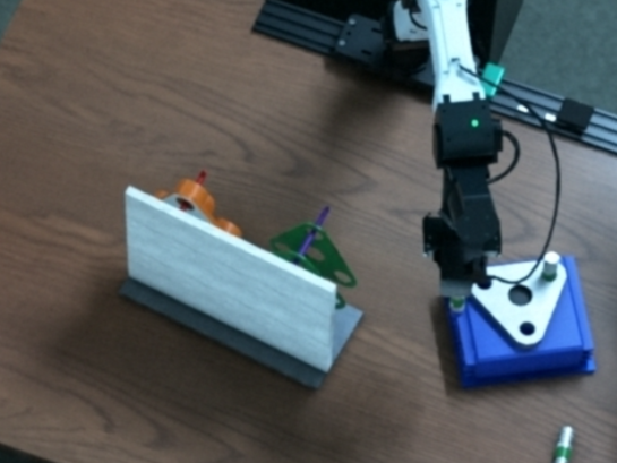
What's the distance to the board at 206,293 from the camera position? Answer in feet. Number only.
15.1

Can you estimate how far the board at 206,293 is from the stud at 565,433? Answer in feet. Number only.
1.7

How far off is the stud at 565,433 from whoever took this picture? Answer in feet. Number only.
15.0

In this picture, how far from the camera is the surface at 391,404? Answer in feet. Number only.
15.1

